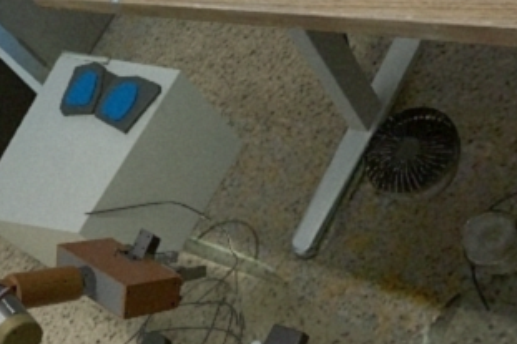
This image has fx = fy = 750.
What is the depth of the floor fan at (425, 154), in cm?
163.6
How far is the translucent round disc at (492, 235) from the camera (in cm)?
147.7
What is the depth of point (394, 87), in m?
1.752
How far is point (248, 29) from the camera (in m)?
2.177
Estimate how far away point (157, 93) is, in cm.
173.0
